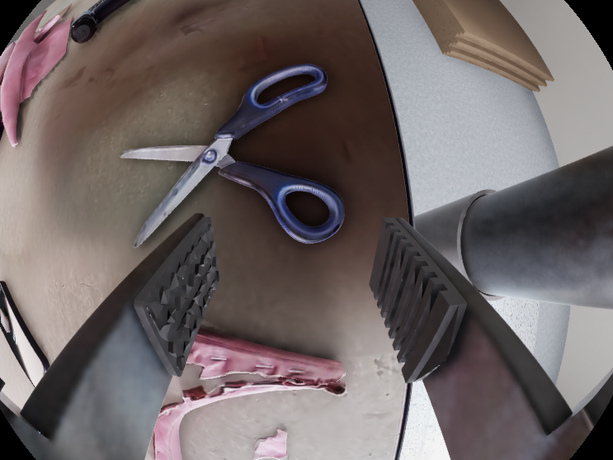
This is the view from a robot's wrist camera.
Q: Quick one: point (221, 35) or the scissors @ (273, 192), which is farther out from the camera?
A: Point (221, 35).
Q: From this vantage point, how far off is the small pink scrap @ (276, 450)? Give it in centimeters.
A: Around 14.6 centimetres.
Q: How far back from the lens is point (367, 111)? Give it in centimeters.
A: Around 18.4 centimetres.
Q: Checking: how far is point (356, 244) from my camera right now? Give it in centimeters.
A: Around 17.1 centimetres.
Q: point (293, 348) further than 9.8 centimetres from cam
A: Yes.
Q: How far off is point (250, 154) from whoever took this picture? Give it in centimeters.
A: Around 17.5 centimetres.
